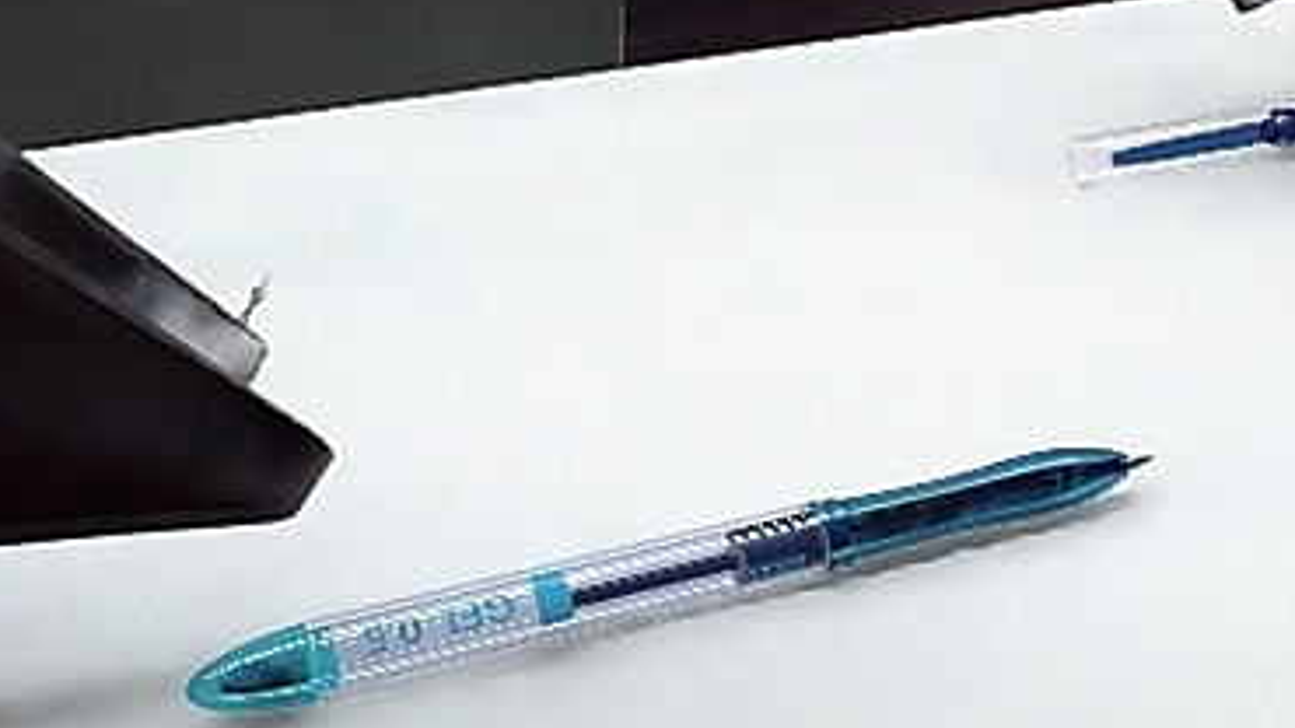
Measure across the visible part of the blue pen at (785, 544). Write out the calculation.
Real span ≈ 13.7 cm
Edges: (185, 695), (1145, 455)
Span in the image = √((1145 − 185)² + (695 − 455)²) = 990 px
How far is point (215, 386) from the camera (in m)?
0.21
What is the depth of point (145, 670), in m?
0.26
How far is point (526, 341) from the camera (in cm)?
37.3
